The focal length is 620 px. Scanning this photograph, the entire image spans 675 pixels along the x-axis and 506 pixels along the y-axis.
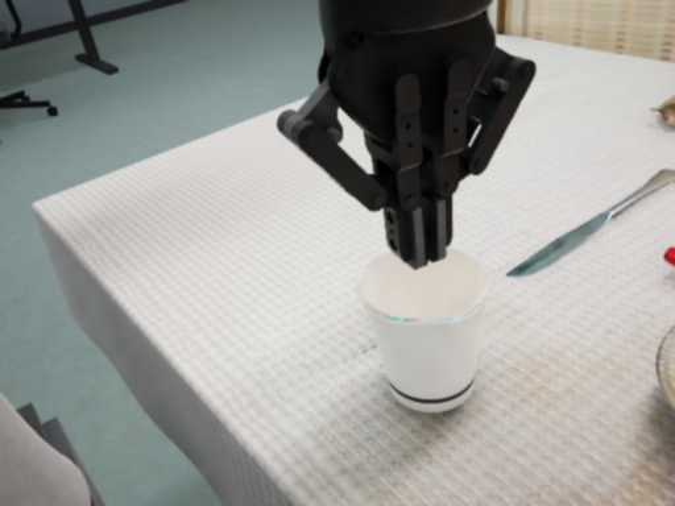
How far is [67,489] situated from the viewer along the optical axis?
1.080 ft

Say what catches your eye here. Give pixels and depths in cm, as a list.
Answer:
- silver metal knife (542,260): 47.5 cm
- white paper cup (418,336): 32.3 cm

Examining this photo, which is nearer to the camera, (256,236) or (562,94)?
(256,236)

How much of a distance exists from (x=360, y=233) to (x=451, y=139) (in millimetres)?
264

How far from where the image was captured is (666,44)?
84.9cm

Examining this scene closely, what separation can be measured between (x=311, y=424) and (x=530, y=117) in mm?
486

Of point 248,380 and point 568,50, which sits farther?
point 568,50

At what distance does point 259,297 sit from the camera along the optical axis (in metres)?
0.48

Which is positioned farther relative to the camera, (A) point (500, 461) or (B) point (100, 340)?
(B) point (100, 340)

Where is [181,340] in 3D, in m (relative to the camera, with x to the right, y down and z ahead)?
(-0.114, 0.064, 0.452)

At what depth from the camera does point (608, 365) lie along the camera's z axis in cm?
37.9

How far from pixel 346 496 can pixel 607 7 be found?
81.9cm

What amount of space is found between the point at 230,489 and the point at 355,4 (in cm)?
34.6

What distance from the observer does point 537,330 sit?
0.41m

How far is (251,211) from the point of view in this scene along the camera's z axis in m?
0.60

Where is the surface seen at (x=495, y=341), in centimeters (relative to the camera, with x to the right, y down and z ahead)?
(10.4, 5.9, 40.9)

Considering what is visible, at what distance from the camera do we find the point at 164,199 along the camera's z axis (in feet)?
2.13

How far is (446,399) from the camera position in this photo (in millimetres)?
359
